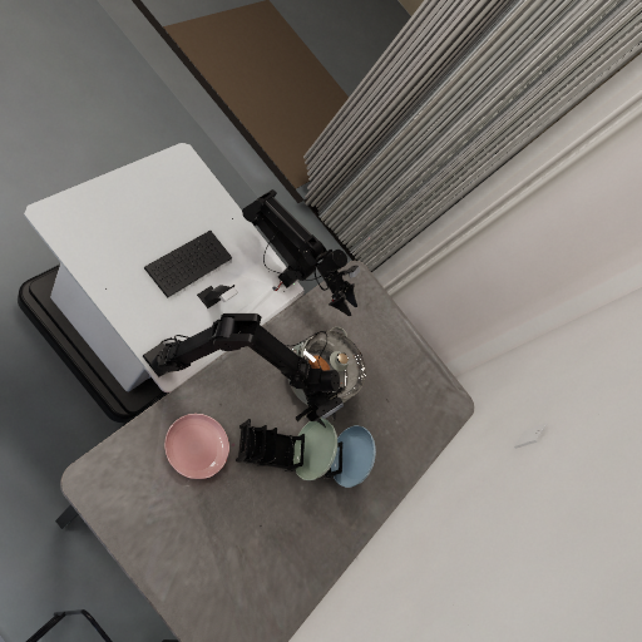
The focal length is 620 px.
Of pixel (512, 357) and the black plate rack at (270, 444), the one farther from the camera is pixel (512, 357).
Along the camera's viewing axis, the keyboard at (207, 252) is 213 centimeters out.
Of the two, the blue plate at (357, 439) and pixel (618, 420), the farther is the blue plate at (357, 439).
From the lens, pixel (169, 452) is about 181 centimeters away.
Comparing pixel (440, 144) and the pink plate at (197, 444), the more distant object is pixel (440, 144).
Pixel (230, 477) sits 188 centimeters from the camera.
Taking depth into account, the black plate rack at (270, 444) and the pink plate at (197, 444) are 24 centimeters apart.
